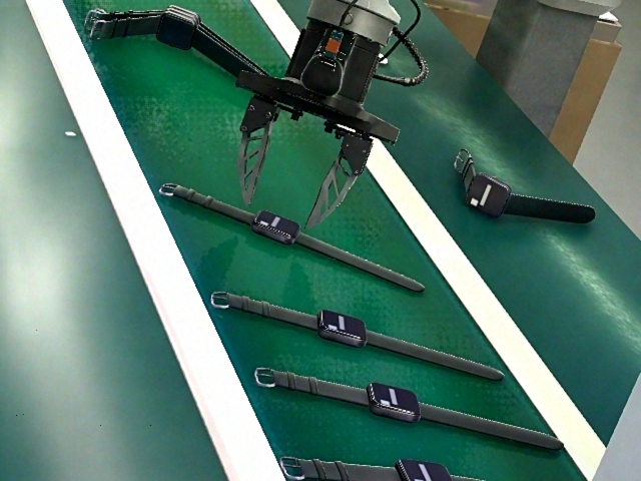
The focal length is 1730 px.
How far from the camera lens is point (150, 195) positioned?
1.52 meters

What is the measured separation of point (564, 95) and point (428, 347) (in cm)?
85.6

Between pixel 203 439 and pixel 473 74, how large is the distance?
101.1 cm

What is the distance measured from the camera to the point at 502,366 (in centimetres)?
145.2

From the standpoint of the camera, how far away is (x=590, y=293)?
5.381 ft

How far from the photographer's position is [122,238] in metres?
1.43

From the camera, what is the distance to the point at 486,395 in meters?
1.40

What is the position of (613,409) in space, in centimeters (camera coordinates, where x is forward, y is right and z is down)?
(144.2, 24.5, 14.1)

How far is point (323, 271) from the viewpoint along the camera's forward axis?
4.936ft

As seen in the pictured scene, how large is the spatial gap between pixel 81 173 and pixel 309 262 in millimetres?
215

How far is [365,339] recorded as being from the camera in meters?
1.39

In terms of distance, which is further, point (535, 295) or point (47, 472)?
point (535, 295)

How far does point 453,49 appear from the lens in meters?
2.18

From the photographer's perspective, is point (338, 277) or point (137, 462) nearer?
point (137, 462)

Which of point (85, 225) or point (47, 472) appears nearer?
point (47, 472)

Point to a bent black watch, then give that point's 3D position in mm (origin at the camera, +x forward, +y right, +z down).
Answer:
(498, 196), at (1716, 177, -43)

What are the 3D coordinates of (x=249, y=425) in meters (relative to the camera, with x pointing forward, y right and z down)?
(1.235, -0.051, 0.132)

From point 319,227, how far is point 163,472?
0.47 m
